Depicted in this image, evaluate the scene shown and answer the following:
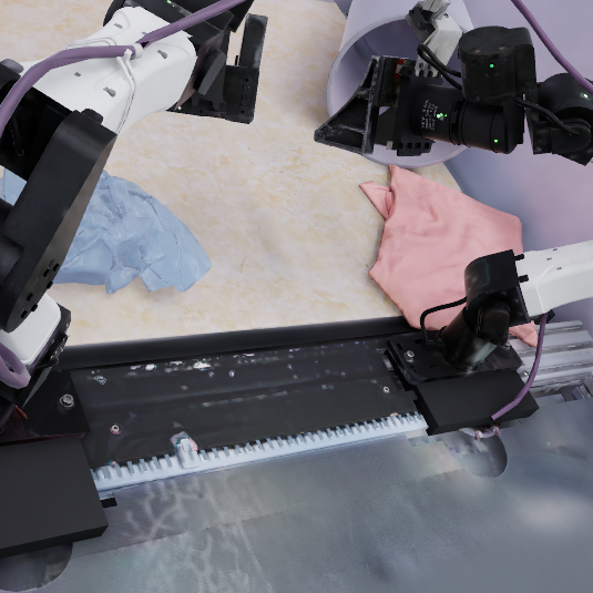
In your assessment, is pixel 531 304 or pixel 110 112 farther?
pixel 531 304

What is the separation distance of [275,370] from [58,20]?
613mm

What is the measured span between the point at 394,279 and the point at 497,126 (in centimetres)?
34.7

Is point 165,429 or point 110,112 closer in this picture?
point 110,112

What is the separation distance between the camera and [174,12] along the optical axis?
0.656m

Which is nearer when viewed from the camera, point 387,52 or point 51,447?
point 51,447

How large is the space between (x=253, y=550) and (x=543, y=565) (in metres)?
0.365

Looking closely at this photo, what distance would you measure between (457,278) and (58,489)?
0.662 m

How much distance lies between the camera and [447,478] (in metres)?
1.068

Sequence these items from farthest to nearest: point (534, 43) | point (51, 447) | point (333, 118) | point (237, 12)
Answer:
point (534, 43) > point (333, 118) > point (51, 447) > point (237, 12)

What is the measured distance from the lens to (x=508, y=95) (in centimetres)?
89.8

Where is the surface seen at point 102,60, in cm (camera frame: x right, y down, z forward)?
(-11.6, -14.2, 54.6)

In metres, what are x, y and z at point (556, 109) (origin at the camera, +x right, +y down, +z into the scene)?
(0.253, -0.182, 0.898)

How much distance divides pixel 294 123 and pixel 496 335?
0.486 meters

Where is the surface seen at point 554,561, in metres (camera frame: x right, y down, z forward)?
(0.296, 0.304, 1.063)

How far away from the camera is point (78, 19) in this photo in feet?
4.275

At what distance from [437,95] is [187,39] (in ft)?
1.290

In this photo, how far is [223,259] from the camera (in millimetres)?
1123

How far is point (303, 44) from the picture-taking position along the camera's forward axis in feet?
5.086

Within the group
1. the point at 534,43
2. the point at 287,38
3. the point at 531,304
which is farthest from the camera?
the point at 287,38

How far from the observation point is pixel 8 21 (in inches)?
48.31

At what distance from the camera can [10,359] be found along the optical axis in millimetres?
569

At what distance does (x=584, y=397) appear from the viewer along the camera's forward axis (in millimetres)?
1330
